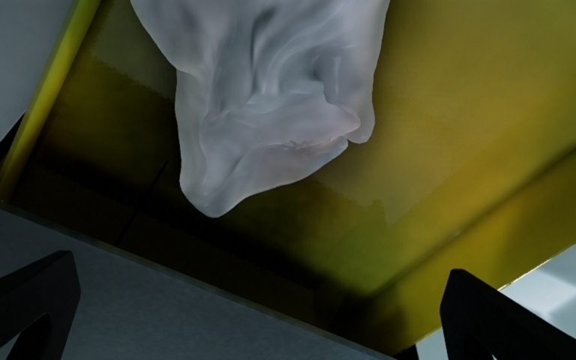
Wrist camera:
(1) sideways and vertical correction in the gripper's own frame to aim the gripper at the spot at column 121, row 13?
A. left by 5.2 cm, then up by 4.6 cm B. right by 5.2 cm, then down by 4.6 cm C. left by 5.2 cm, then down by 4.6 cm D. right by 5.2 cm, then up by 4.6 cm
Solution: A.
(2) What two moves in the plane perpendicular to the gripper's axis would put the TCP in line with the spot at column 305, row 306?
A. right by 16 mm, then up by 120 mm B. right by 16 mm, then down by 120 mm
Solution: B.
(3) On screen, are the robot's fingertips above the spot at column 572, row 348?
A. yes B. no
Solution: A.
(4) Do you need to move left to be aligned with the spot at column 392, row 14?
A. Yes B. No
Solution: B.
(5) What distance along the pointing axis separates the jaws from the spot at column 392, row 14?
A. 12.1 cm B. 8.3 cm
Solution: B.
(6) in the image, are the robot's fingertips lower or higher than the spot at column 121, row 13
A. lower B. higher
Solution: A.
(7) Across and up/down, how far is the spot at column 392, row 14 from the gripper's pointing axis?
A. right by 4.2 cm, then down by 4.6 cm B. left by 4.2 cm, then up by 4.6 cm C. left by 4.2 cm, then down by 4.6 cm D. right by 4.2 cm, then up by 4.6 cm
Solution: D.
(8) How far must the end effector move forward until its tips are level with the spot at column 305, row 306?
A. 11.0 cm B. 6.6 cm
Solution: A.
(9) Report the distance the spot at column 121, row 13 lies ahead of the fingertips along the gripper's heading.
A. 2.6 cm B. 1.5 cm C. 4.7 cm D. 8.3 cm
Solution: D.
